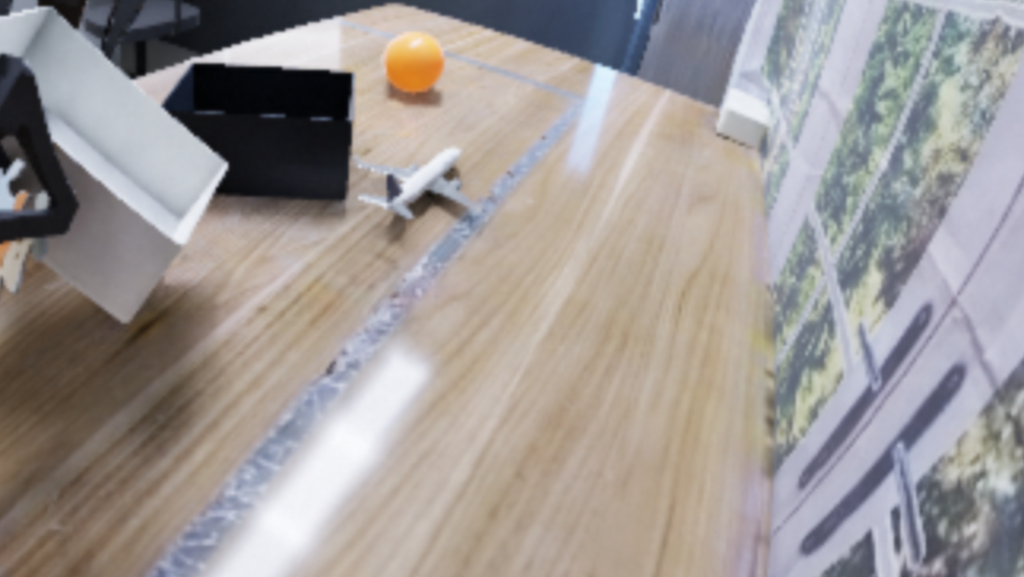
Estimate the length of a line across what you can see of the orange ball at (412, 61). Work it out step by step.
Physical size: about 7.2 cm
Edges: (383, 61), (443, 61)
Size in the image = 443 - 383 = 60 px
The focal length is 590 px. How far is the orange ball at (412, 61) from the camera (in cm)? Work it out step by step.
Depth = focal length * physical size / size in the image = 590 * 7.2 / 60 = 70.8 cm
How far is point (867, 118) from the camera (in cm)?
38.4
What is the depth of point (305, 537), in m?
0.234
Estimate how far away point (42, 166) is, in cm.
16.0
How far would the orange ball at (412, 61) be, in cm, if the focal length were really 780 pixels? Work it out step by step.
Depth = focal length * physical size / size in the image = 780 * 7.2 / 60 = 93.6 cm
